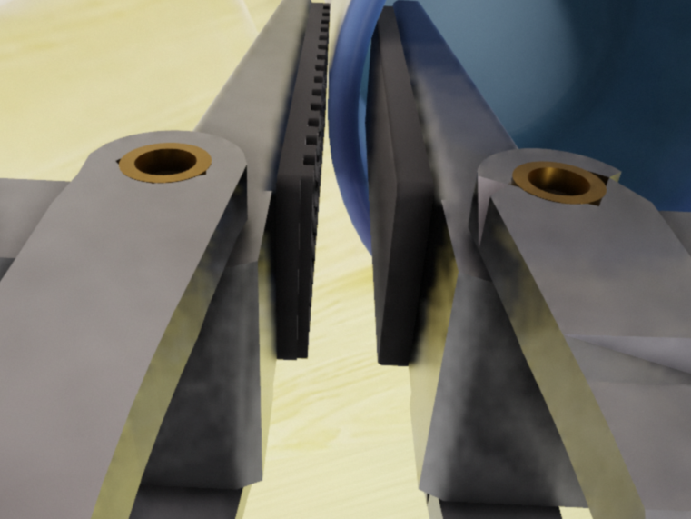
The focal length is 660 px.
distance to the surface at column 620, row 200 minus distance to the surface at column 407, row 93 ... -3 cm.
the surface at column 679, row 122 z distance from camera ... 14 cm.
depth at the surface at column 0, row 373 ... 3 cm.
